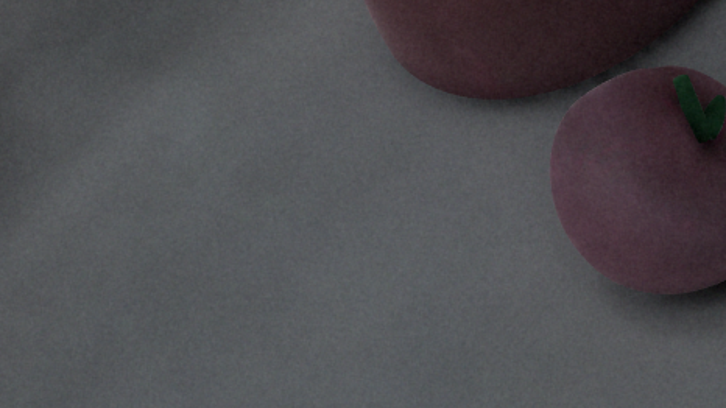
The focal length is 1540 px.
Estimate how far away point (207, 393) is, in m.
0.506
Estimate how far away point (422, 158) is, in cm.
51.8
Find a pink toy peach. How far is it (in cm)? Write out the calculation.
Position in the image: (661, 195)
Opposite edges: (615, 76), (718, 283)
Size in pixels = √((718 - 615)² + (283 - 76)²) = 231 px
True size ≈ 6.4 cm
Depth = focal length · true size / size in pixels = 1540 · 6.4 / 231 = 42.7 cm
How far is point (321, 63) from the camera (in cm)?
56.8
